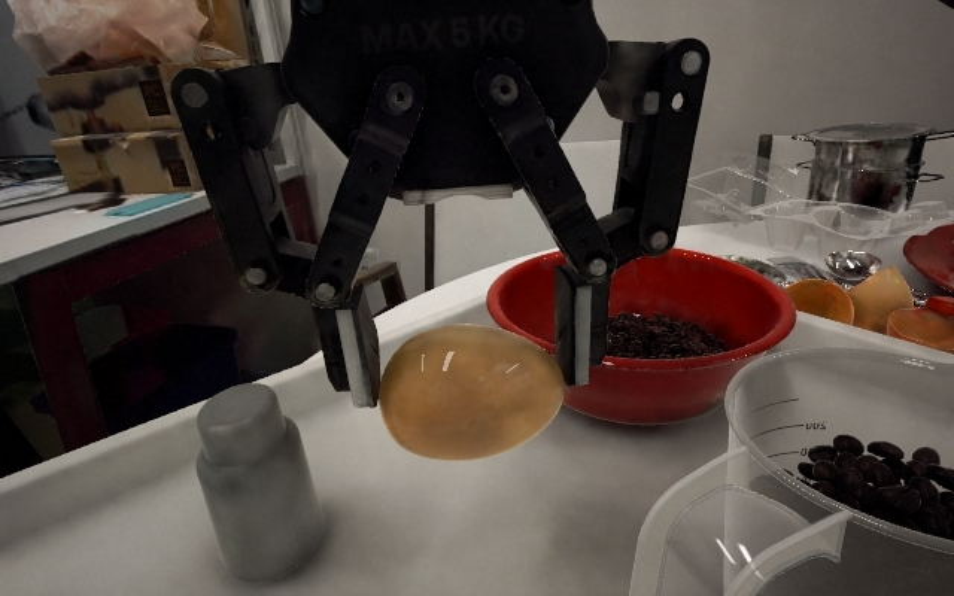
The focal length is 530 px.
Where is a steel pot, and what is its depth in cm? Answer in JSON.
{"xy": [892, 186], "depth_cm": 49.9}
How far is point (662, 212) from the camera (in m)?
0.152
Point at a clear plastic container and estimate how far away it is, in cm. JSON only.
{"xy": [863, 233], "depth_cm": 46.1}
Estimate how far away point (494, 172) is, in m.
0.145
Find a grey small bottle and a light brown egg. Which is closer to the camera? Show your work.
Grey small bottle: at (255, 511), depth ≈ 19.3 cm
Light brown egg: at (491, 414), depth ≈ 15.9 cm
Comparison: 15.9 < 19.3
Answer: light brown egg
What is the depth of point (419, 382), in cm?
16.0
